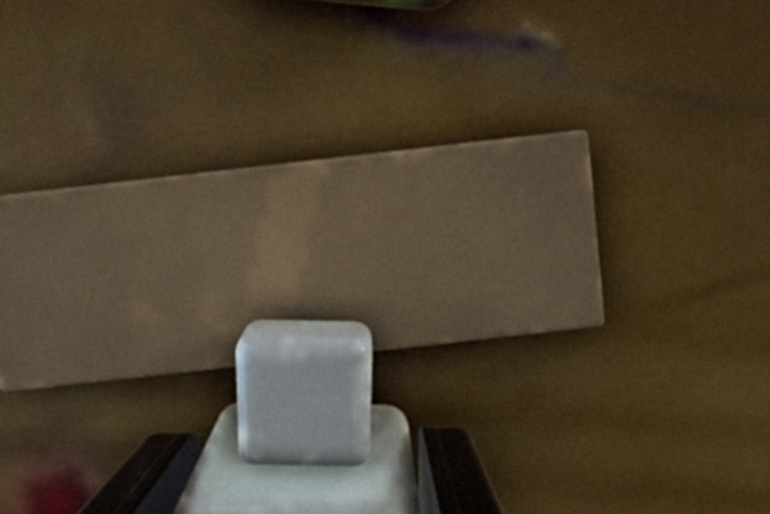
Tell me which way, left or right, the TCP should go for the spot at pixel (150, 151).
left
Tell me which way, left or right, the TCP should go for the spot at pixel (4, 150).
left
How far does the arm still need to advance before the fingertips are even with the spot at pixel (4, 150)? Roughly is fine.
About 0.01 metres.
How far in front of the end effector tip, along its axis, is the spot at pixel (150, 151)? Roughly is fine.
0.01 metres more.
